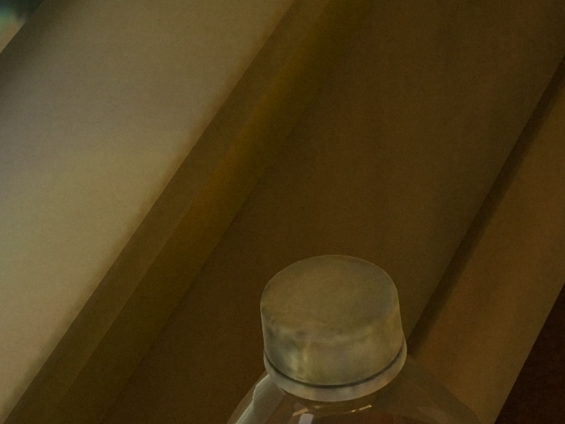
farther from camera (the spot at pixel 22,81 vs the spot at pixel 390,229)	The spot at pixel 390,229.
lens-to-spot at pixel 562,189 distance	5.5 ft.
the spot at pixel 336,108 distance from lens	4.3 ft.
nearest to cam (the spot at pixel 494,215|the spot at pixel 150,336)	The spot at pixel 150,336.
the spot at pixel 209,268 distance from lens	3.9 ft.
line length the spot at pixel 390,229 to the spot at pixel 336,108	0.4 ft.
